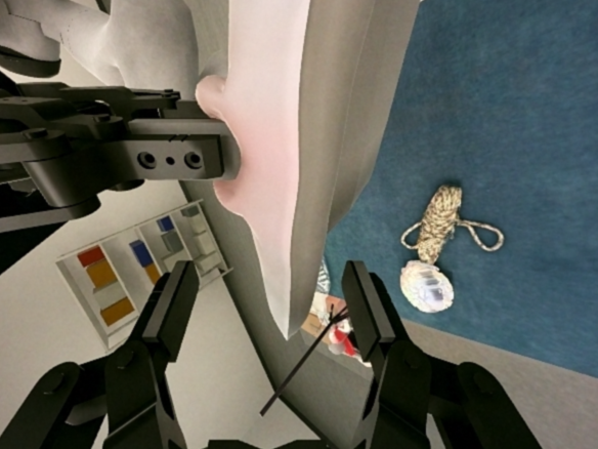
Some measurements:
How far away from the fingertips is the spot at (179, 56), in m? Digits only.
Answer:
0.327
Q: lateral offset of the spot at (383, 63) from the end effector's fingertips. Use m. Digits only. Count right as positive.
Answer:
0.081
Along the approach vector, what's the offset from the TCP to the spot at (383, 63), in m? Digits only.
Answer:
0.114
